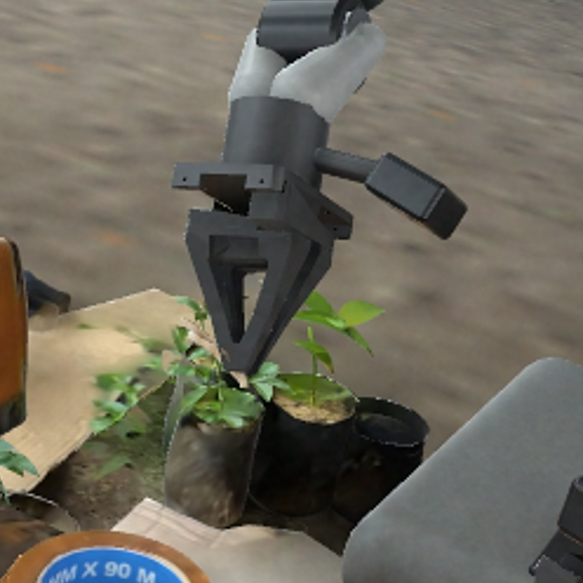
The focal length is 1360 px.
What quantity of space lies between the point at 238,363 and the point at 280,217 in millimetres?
85

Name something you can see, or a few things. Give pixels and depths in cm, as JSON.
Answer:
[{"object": "plant bag", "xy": [205, 494], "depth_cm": 130.1}]

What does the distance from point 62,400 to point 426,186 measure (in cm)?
82.0

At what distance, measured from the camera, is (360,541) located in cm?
101.8

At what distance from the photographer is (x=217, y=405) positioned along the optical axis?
52.62 inches

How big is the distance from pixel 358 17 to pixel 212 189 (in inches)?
5.23

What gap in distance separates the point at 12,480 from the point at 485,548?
0.479 m

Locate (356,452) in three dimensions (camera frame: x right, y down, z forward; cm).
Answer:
(6.5, 16.2, 136.3)

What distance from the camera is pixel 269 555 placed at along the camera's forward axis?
127.3 centimetres

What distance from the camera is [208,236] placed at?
72.4 cm

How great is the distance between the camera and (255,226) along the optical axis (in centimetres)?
71.3

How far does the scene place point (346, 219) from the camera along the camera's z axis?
2.503 feet

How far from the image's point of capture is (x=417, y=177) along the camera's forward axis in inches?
27.01

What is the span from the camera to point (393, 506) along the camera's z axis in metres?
1.041

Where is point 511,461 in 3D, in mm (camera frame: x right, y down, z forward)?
(185, 144, 1139)
